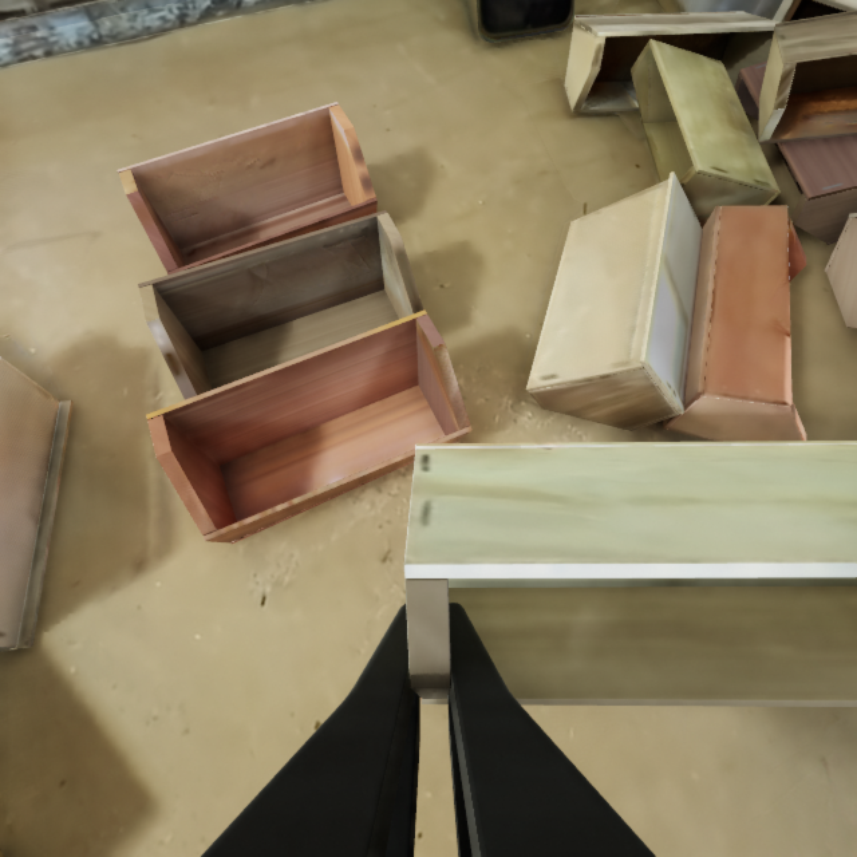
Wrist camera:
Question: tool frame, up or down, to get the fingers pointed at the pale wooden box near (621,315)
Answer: Move the gripper up.

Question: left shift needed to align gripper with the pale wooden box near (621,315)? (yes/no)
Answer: No

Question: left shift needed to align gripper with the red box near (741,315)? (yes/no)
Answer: No

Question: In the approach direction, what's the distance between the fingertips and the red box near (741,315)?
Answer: Around 16.6 centimeters forward.

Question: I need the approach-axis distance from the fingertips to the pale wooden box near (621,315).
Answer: 16.2 centimeters in the pointing direction.

